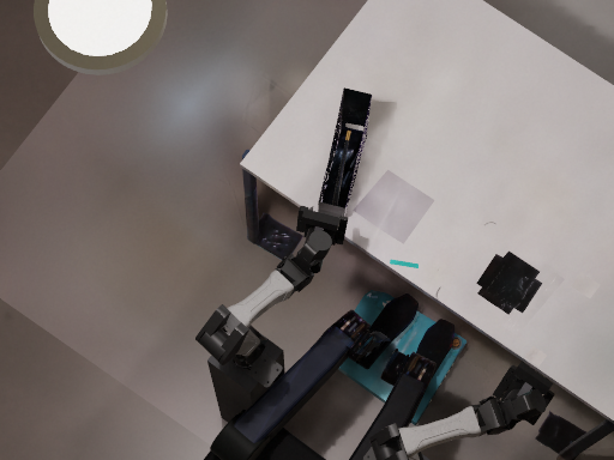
**Question:** Say which is more distant from the camera: the surface at (48, 151) or the surface at (397, 135).
**Answer:** the surface at (48, 151)

**Question:** Which object, the surface at (16, 53) or the surface at (441, 123), has more distance to the camera?
**Answer:** The surface at (16, 53) lies farther out.

**Question:** What is the distance between the camera and the surface at (251, 302)?
**Answer:** Its depth is about 421 centimeters.

